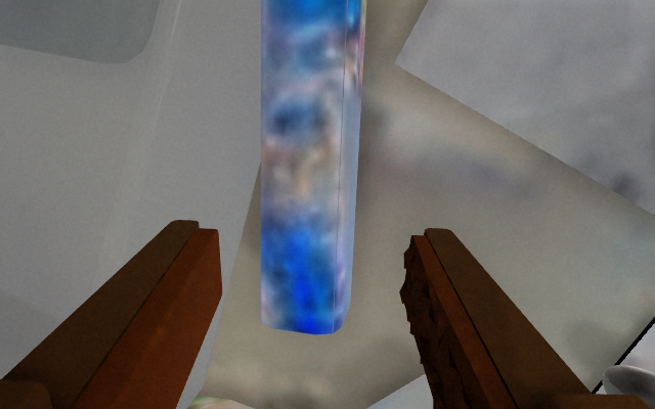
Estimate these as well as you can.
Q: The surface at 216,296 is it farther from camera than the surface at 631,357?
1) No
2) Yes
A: 1) No
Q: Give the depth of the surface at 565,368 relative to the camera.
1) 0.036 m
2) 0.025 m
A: 1) 0.036 m
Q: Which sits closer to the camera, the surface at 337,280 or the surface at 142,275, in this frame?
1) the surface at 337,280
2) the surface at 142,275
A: 2) the surface at 142,275
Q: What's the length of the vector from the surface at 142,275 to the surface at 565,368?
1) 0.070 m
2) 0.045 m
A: 2) 0.045 m
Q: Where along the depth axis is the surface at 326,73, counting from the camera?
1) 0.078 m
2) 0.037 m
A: 1) 0.078 m
